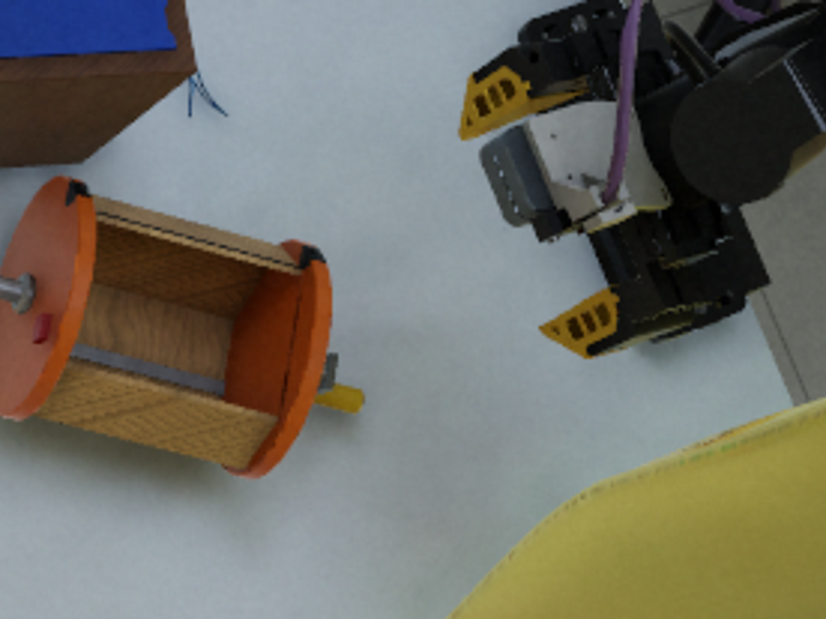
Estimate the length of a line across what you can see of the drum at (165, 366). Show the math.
Real size ≈ 12.2 cm
Endpoints: (146, 445), (202, 224)
Apparent size = √((202 - 146)² + (445 - 224)²) = 228 px
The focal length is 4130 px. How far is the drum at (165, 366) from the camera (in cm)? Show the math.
Distance from the camera = focal length × real size / apparent size = 4130 × 12.2 / 228 = 221.0 cm
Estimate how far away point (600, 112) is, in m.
1.88
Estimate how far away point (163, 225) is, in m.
2.16
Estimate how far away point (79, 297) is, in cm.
209.6
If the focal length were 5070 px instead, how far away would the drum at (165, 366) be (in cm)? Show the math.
Distance from the camera = focal length × real size / apparent size = 5070 × 12.2 / 228 = 271.3 cm
